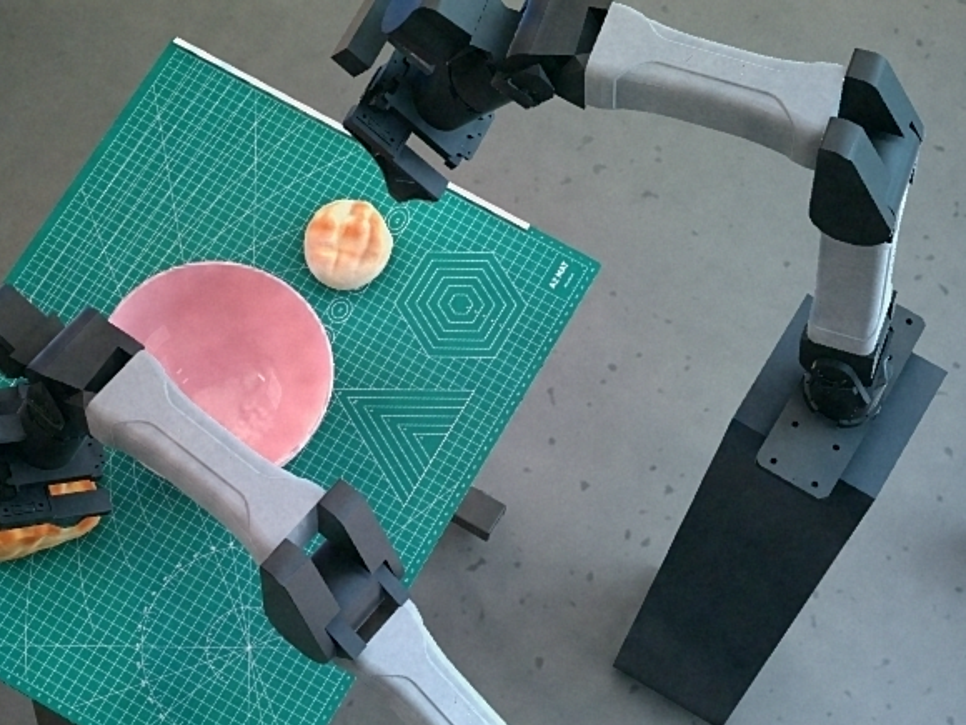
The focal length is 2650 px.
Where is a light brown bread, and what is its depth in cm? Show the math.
Location: (350, 229)
Edges: (348, 200), (348, 289)
Apparent span = 289 − 200 = 89 px
Real span ≈ 7.9 cm
Distance = focal length × real span / apparent span = 2650 × 7.9 / 89 = 235.2 cm
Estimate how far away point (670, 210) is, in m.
3.22
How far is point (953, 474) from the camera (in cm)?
310.4
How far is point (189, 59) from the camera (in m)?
2.44
